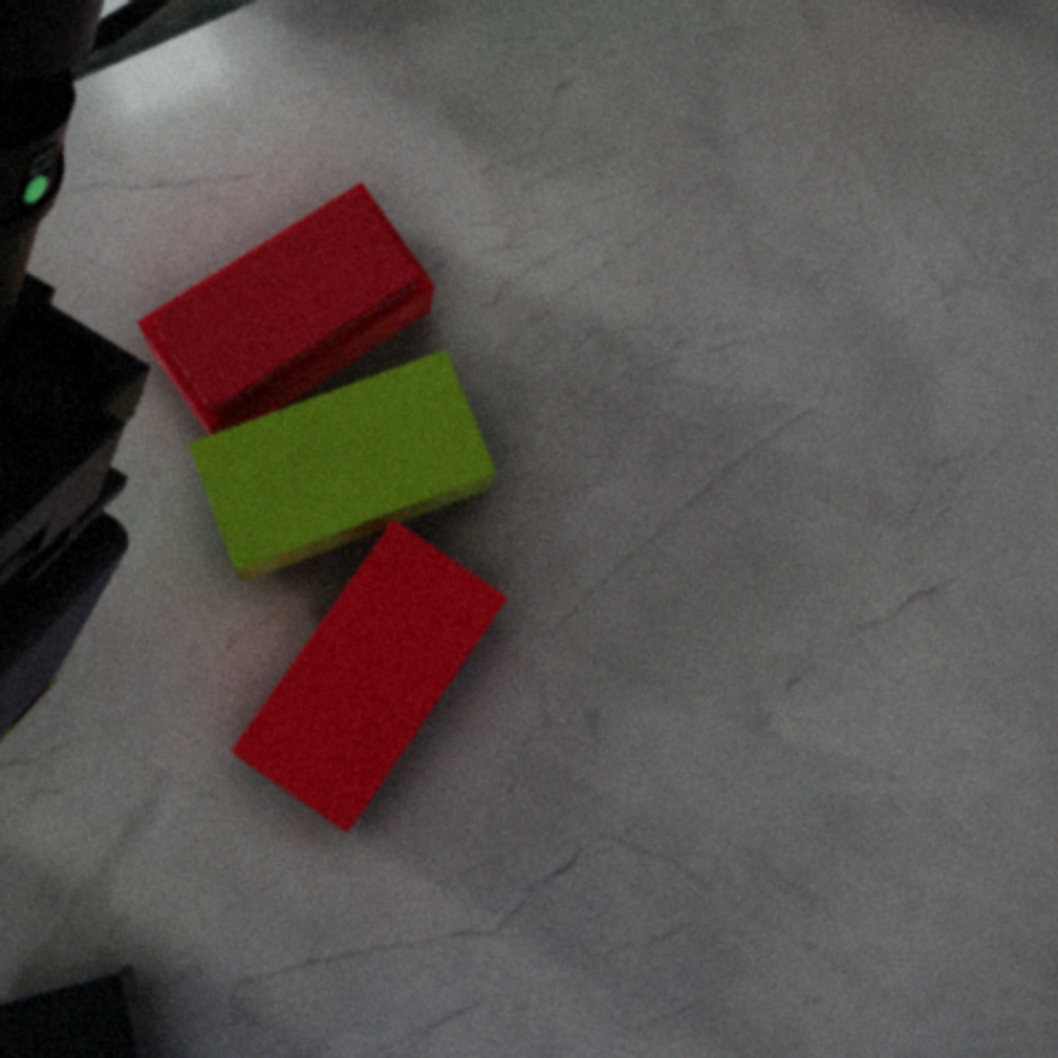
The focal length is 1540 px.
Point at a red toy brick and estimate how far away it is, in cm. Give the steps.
Location: (358, 646)
Endpoints: (288, 792), (450, 557)
Span in pixels = √((450 - 288)² + (792 - 557)²) = 285 px
Physical span ≈ 6.4 cm
Depth = focal length · physical span / span in pixels = 1540 · 6.4 / 285 = 34.6 cm
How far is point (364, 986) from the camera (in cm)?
35.8
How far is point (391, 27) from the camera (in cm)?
40.0
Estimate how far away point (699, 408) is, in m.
0.386
